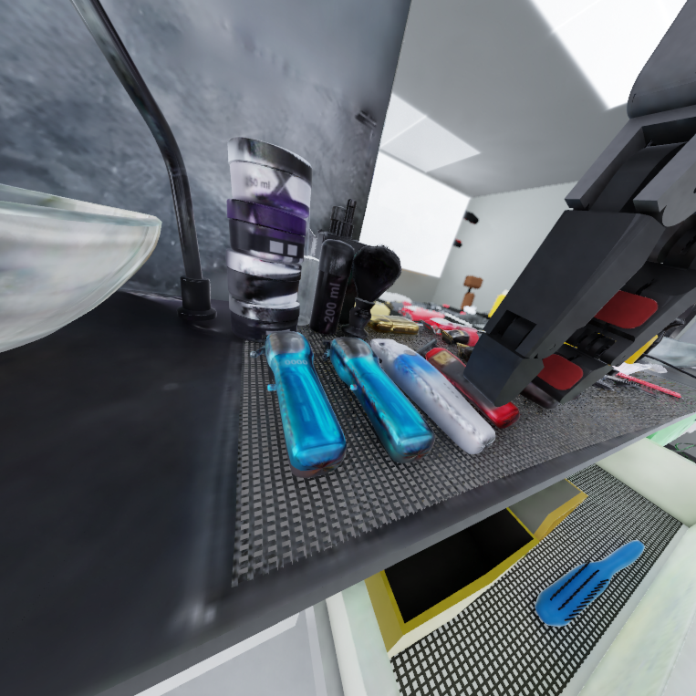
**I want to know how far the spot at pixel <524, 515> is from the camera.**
23 centimeters.

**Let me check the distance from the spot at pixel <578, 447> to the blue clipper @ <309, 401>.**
29 centimeters.

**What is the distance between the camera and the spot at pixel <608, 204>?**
12 centimeters.

